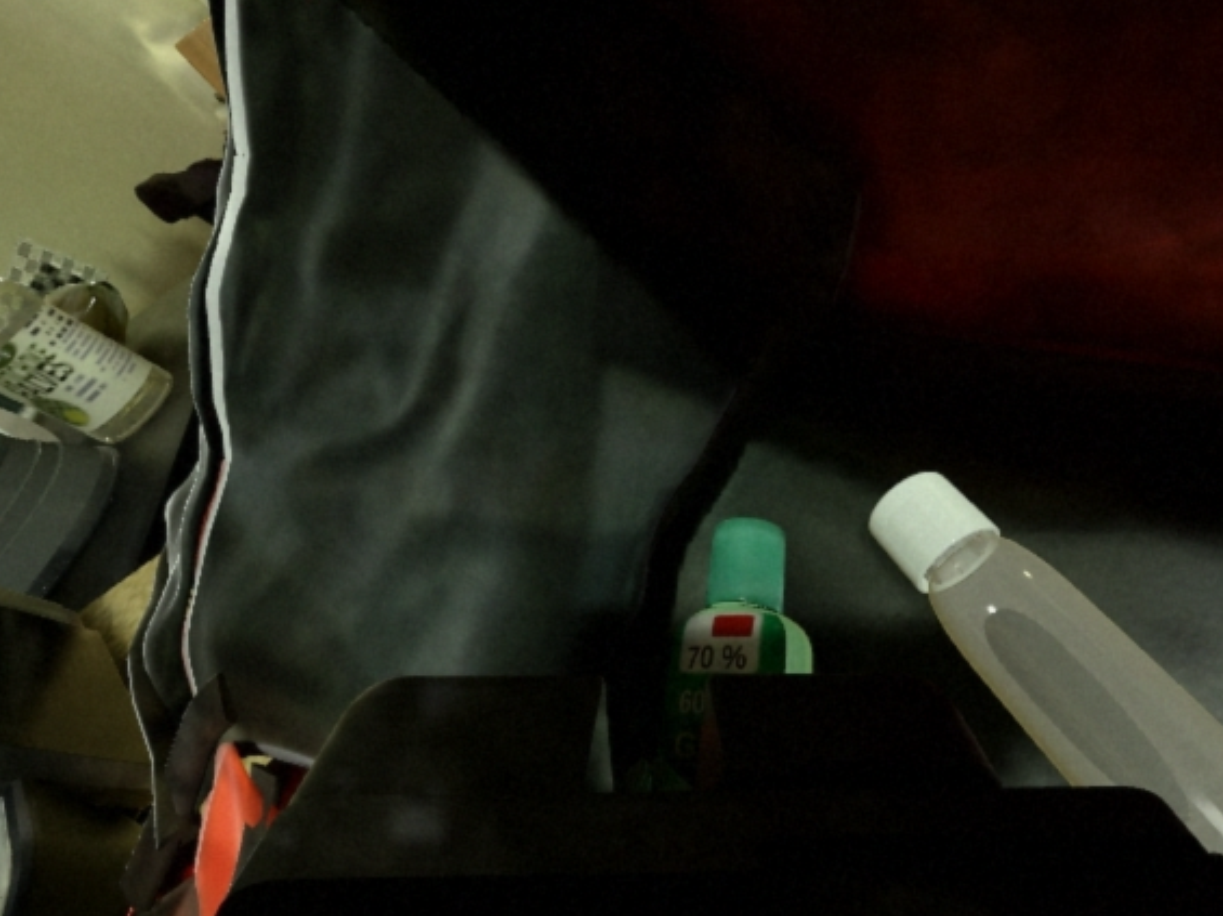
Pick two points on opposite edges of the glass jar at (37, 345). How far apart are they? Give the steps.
Physical size ≈ 9.0 cm
Opposite edges: (13, 398), (55, 307)
Size in the image = √((55 - 13)² + (398 - 307)²) = 100 px
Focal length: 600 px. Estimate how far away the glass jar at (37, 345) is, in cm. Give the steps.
Distance = focal length × physical size / size in the image = 600 × 9.0 / 100 = 54.0 cm
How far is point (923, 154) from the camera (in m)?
0.170
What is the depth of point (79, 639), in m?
0.340
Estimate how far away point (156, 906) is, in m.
0.127
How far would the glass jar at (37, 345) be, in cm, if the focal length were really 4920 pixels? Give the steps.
Distance = focal length × physical size / size in the image = 4920 × 9.0 / 100 = 442.8 cm
